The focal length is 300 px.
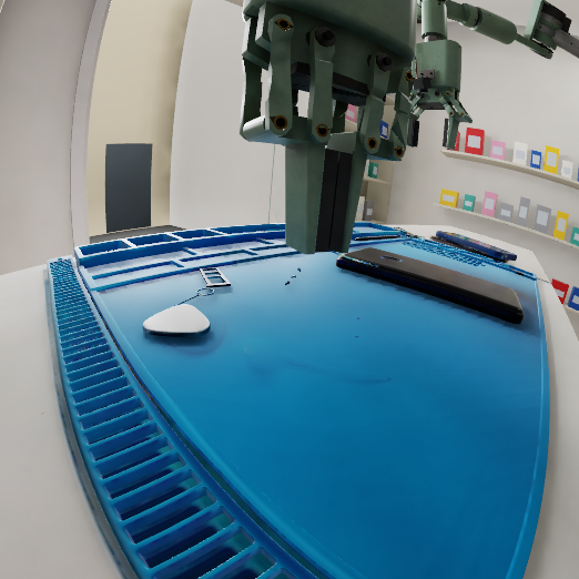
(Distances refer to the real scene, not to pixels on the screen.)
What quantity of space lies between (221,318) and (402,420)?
9.7cm

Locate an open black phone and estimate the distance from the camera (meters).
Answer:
(408, 284), 0.214 meters

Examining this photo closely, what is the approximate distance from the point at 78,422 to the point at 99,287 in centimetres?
12.1

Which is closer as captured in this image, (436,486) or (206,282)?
(436,486)

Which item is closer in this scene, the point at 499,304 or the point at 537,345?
the point at 537,345

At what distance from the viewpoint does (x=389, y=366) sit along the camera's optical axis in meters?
0.116

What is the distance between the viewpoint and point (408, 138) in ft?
1.446

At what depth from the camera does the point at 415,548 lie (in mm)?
44

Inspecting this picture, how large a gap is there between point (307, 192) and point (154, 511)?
0.126 meters

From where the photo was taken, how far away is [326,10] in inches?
3.43

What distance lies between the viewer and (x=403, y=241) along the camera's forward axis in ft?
1.508

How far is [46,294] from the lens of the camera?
0.159 meters

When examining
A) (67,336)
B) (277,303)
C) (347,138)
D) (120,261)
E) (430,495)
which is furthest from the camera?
(120,261)

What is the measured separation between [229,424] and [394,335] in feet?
0.317

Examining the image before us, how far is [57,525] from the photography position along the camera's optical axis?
0.038 metres

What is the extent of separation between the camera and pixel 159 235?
0.300 metres

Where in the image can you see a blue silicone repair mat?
(427, 409)

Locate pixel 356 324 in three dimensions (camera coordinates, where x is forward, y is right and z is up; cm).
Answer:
(15.2, 3.5, -1.8)

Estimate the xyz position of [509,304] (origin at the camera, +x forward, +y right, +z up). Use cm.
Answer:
(17.4, 15.9, -0.8)
